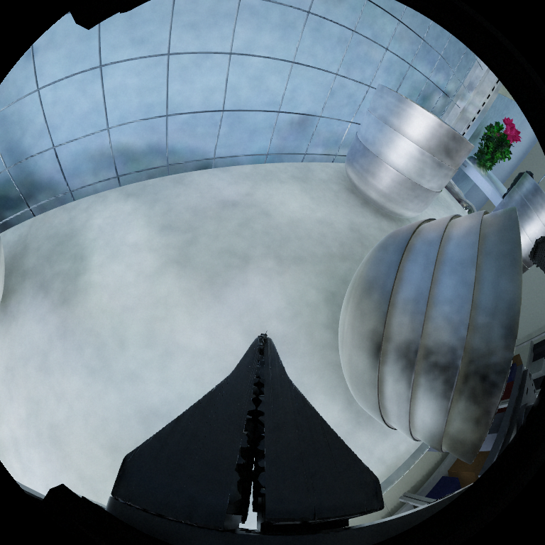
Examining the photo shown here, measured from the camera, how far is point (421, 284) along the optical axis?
0.222ft

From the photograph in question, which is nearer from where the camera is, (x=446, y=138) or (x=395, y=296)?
(x=395, y=296)

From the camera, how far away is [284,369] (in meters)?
0.07

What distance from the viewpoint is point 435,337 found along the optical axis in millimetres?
58

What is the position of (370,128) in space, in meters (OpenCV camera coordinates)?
(0.106, -0.155, 0.196)

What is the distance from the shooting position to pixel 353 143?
9.21 inches

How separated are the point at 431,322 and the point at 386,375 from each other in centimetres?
2.8

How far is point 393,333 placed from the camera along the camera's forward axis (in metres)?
0.07

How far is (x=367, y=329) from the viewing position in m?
0.08

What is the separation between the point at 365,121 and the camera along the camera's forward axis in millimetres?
203

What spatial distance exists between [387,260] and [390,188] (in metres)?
0.17

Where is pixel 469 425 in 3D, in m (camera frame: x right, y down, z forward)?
(0.062, 0.048, 0.040)

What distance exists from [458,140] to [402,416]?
23.6cm

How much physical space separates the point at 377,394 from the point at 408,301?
4.1cm

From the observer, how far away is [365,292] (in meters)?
0.09

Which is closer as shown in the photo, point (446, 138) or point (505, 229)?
point (505, 229)

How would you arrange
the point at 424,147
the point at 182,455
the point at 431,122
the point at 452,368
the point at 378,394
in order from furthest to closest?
the point at 424,147 → the point at 431,122 → the point at 378,394 → the point at 452,368 → the point at 182,455
